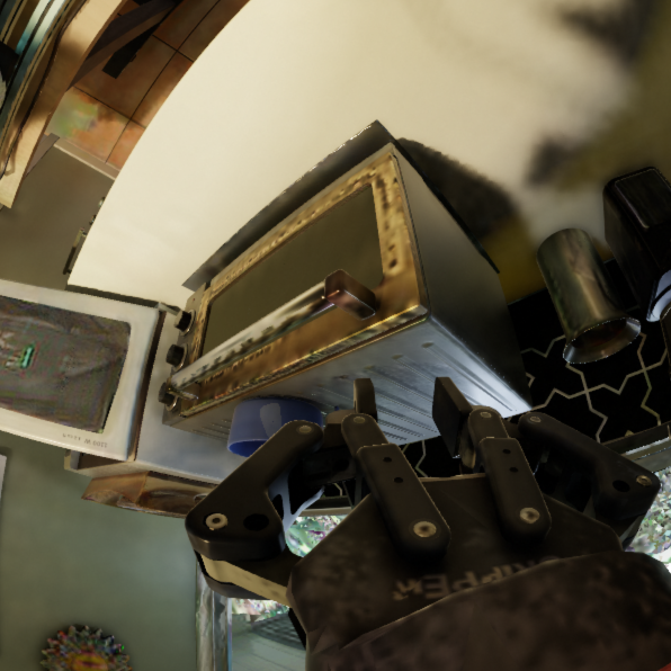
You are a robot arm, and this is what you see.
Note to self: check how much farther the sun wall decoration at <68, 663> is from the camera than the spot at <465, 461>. about 0.401 metres
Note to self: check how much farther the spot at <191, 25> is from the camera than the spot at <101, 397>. about 0.339 metres
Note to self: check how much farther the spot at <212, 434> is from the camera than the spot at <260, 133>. about 0.131 metres
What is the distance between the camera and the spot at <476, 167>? about 0.409 metres
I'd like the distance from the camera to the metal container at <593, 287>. about 0.423 metres
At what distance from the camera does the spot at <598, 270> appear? about 0.432 metres
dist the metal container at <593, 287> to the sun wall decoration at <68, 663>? about 1.490 metres
